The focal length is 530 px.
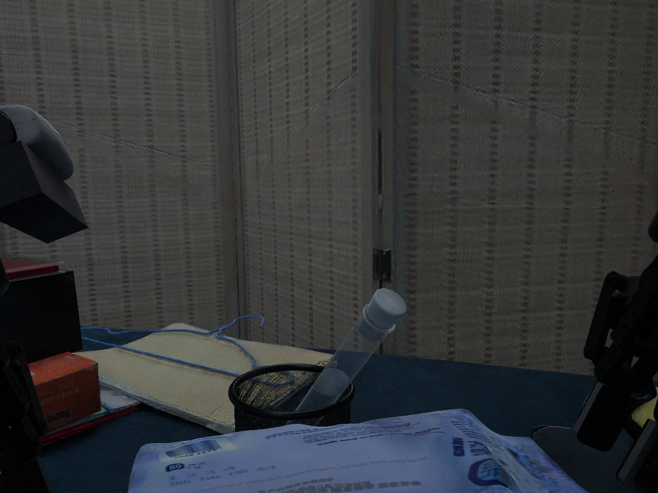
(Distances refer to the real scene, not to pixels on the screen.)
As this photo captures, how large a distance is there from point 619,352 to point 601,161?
61.1 centimetres

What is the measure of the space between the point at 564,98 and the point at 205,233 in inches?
28.46

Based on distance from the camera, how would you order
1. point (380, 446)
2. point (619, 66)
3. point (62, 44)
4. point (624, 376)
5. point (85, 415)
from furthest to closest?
point (62, 44)
point (619, 66)
point (85, 415)
point (624, 376)
point (380, 446)

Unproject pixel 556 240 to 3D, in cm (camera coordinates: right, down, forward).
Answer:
(35.1, -0.9, 84.5)

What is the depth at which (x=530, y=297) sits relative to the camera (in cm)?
84.7

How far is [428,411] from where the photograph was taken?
0.561 m

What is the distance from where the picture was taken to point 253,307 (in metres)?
1.131

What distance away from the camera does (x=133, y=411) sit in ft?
1.809

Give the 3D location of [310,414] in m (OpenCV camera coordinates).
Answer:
(-0.012, 0.108, 0.339)

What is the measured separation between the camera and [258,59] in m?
0.999

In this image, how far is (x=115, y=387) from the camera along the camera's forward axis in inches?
22.47

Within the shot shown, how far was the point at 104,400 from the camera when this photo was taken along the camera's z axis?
552 mm

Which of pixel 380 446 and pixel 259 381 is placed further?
pixel 259 381

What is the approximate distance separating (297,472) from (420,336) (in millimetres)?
566

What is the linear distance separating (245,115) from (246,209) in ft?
0.642

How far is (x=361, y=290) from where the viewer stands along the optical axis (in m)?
0.790
